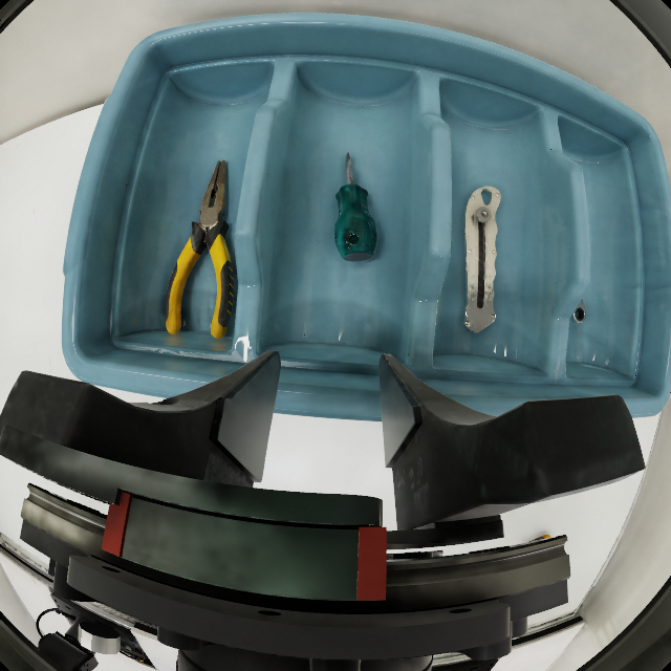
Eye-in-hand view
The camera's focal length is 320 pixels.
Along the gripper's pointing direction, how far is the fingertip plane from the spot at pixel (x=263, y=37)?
About 20.8cm

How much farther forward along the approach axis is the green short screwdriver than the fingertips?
About 11.0cm

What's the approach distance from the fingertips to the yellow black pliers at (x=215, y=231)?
About 13.0cm

